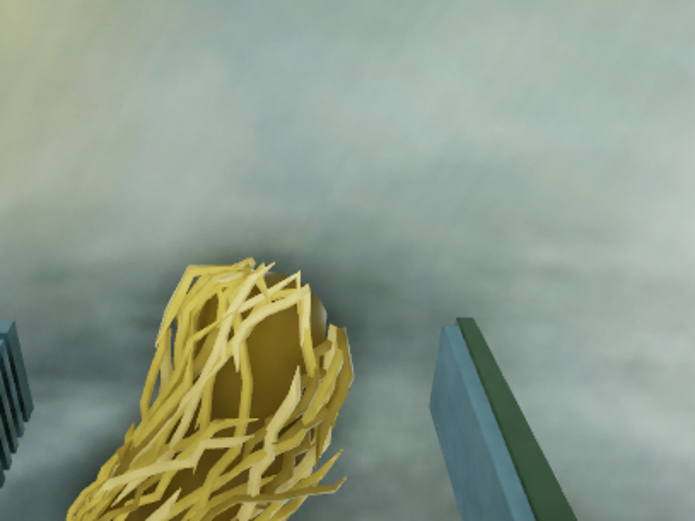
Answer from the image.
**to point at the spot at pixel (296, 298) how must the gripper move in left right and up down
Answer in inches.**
right: 0.6 in, then up: 0.4 in

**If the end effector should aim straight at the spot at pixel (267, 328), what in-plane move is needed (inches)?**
right: 0.3 in, then up: 0.1 in

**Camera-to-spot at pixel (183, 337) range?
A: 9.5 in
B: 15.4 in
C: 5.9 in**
C

